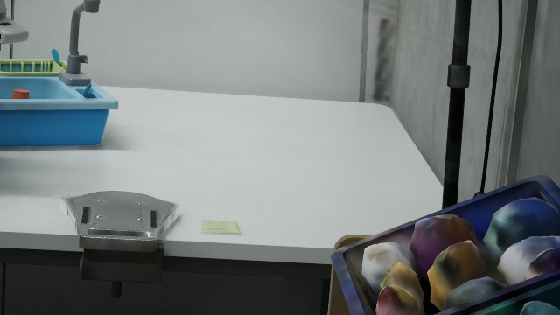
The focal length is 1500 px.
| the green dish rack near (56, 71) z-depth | 3.2 m |
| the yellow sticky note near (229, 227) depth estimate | 2.5 m |
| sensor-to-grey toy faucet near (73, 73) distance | 3.1 m |
